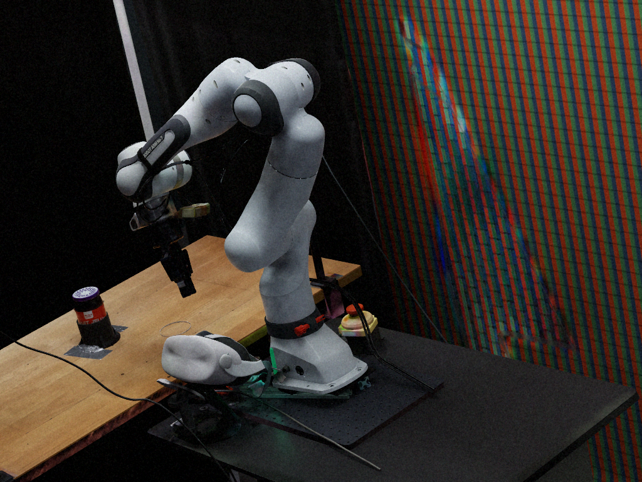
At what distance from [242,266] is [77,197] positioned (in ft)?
4.152

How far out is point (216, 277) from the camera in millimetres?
4461

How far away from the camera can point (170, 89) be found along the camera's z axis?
15.527ft

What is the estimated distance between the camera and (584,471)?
3.544m

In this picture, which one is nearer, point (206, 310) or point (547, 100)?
point (547, 100)

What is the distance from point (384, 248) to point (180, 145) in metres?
1.131

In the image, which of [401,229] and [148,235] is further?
[401,229]

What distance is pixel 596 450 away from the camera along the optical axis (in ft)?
14.265

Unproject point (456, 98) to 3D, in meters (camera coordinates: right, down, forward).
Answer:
(0.329, -0.346, 4.169)

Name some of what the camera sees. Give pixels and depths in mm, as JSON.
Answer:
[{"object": "container", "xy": [86, 307], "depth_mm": 4162}, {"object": "vr hand controller", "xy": [184, 408], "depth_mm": 3660}, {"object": "white vr headset", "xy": [229, 369], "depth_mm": 3581}]

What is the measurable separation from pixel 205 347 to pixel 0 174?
1.236 m

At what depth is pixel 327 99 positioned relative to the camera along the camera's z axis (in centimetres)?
421.8

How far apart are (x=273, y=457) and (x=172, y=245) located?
0.568 meters

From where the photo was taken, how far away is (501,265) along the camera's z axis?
430.4 centimetres

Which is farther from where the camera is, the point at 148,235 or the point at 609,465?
the point at 609,465

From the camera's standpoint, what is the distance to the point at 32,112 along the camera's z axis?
459.6 centimetres

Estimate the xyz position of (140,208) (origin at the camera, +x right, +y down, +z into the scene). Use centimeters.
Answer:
(-40.2, -7.2, 380.0)

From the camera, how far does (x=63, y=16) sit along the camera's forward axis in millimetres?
4624
